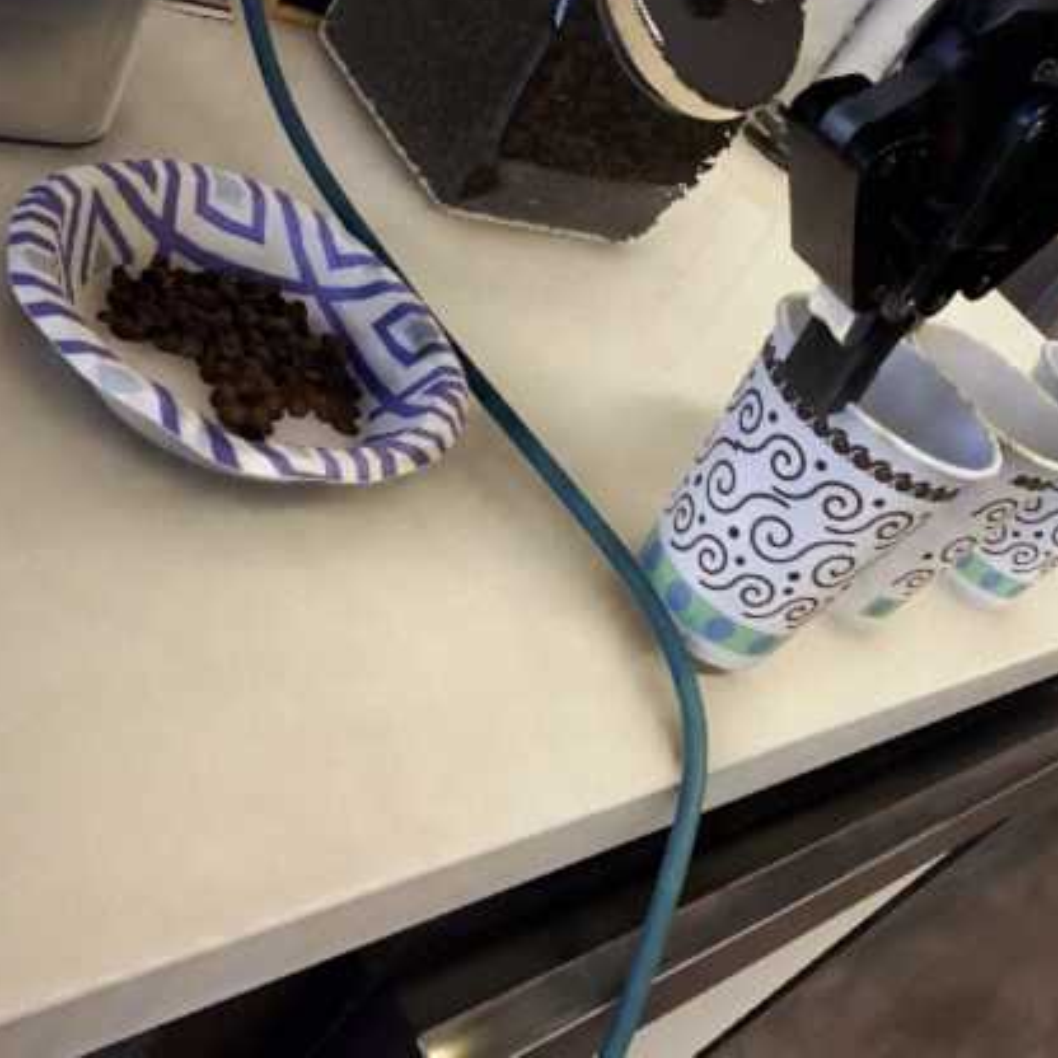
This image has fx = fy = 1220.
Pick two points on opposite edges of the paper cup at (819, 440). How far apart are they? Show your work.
Actual span ≈ 12.6 cm
Edges: (648, 579), (925, 356)
Span in pixels = √((925 − 648)² + (579 − 356)²) = 356 px
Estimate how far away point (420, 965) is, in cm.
36.6
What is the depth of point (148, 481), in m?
0.36
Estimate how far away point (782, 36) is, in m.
0.58
